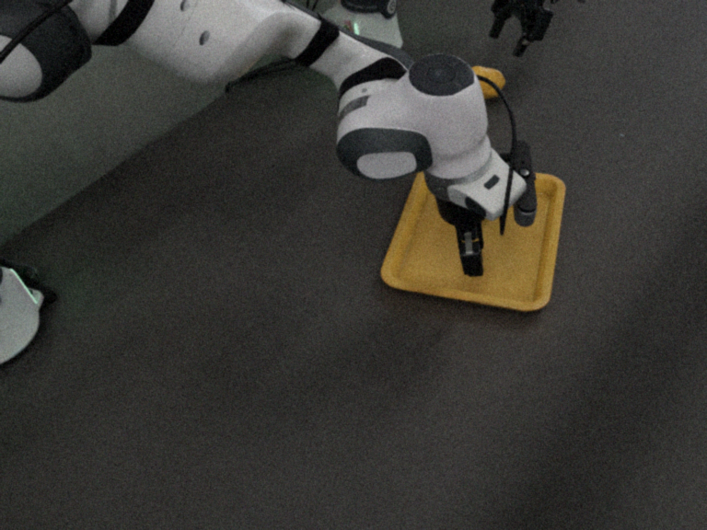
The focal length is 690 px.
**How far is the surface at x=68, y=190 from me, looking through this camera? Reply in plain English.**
About 1342 mm.

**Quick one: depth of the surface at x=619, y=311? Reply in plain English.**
1054 mm.

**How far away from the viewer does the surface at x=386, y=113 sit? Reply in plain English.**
About 772 mm from the camera.

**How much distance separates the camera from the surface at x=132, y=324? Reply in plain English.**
1093 mm or so.

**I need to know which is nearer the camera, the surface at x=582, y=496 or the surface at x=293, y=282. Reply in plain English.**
It's the surface at x=582, y=496.

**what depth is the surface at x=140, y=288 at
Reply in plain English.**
Looks like 1148 mm.

